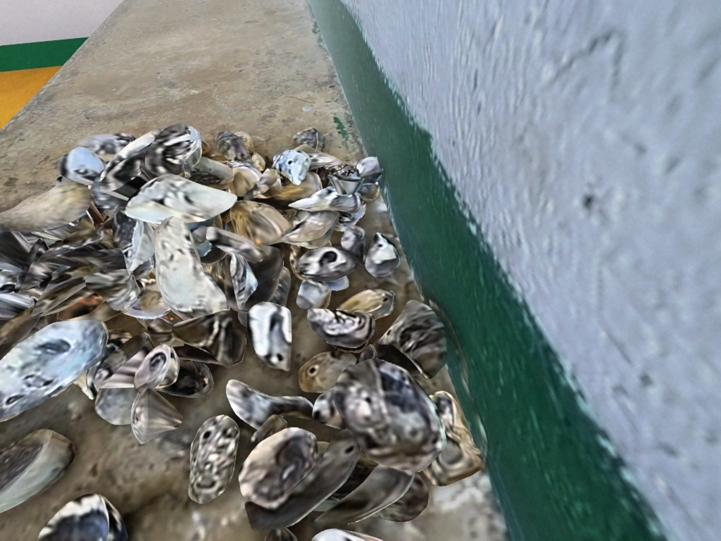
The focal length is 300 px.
Report the depth value at pixel (322, 303). (Unit: centimeters) 23.2
Which of the white oyster shell at (55, 344) or pixel (130, 167) is the shorter distance from the camera? white oyster shell at (55, 344)
Compared with pixel (217, 451), is pixel (36, 299) farther from the camera? Yes.
How far is it from the white oyster shell at (55, 344) over to pixel (130, 167) (centimeters)? 13.2
Between pixel (198, 246) and pixel (409, 406), which is at greater depth? pixel (198, 246)
distance from camera to pixel (410, 458) (centimeters)? 15.2
For the log: distance between pixel (36, 299) and pixel (410, 458) (centimeters)? 29.3
Distance of pixel (198, 246) relative to pixel (322, 303) (centimeters)? 12.1
